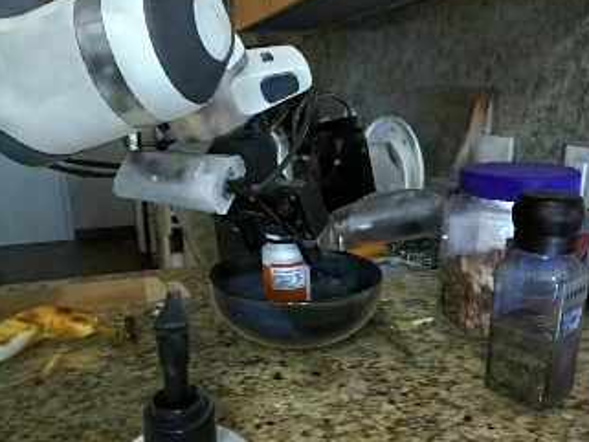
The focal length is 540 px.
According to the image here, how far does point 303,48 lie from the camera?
89.27 inches

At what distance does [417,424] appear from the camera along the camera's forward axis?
17.07 inches

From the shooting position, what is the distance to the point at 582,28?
93.8 cm

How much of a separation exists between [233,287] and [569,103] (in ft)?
2.288

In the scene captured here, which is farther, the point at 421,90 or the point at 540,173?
the point at 421,90

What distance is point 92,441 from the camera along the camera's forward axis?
0.408 meters

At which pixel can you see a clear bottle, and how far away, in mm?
(529, 307), 438 mm

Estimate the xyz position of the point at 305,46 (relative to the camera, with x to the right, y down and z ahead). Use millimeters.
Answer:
(40, -710, 2244)

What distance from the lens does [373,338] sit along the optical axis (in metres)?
0.582

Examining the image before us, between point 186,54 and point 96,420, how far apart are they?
11.99 inches

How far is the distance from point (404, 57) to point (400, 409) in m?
1.216

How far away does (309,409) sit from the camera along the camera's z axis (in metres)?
0.452

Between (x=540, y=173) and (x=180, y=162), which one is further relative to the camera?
(x=540, y=173)

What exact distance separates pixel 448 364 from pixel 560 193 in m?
0.192

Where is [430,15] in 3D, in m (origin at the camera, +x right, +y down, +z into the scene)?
(0.327, -0.499, 1.362)

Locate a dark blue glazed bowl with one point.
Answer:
[241,283]

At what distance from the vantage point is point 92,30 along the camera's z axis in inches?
12.36

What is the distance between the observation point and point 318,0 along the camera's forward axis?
4.654ft
